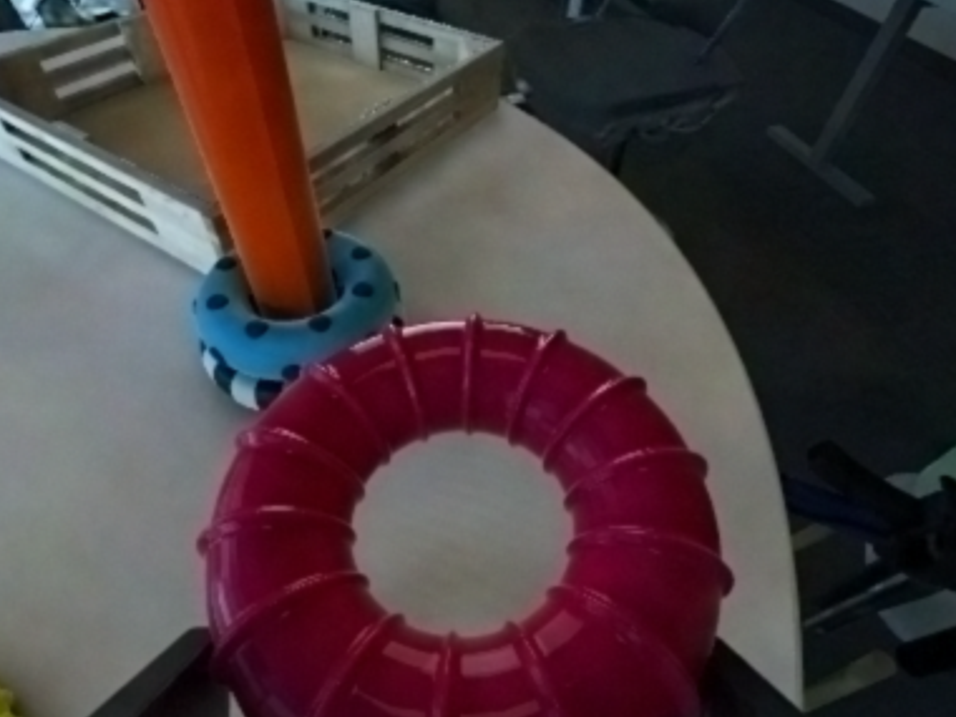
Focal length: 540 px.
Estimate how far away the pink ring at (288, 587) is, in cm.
8.5
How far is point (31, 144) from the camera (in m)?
0.36
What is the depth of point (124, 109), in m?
0.46
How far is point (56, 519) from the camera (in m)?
0.23
